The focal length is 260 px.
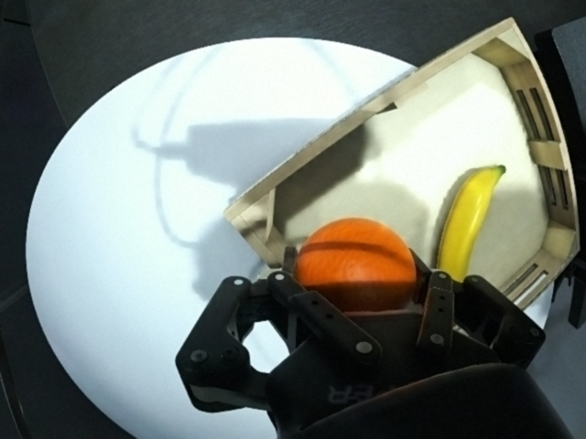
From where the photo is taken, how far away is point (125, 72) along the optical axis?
82.5 centimetres

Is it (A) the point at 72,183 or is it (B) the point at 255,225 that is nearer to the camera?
(B) the point at 255,225

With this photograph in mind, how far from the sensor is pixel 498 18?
675 mm

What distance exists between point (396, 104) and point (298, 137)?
87 mm

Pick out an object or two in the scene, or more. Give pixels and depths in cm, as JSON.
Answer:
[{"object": "yellow banana", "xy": [465, 229], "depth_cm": 18.6}]

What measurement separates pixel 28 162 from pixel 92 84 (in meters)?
0.476

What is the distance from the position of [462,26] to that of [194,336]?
1.343 meters

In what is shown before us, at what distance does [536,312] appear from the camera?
0.265 m

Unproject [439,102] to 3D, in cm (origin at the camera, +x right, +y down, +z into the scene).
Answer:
(13.1, -10.5, 18.8)

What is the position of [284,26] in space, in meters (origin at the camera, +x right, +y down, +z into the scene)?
(-0.033, -0.726, 0.779)

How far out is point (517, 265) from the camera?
9.23 inches

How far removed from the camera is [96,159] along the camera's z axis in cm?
21.4

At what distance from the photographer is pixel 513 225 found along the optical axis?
0.219m

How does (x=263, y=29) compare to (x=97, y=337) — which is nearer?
(x=97, y=337)

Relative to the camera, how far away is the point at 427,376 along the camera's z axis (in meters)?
0.061

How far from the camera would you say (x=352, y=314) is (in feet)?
0.312

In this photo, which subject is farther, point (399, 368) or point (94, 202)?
point (94, 202)

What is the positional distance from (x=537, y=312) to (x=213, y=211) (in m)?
0.503
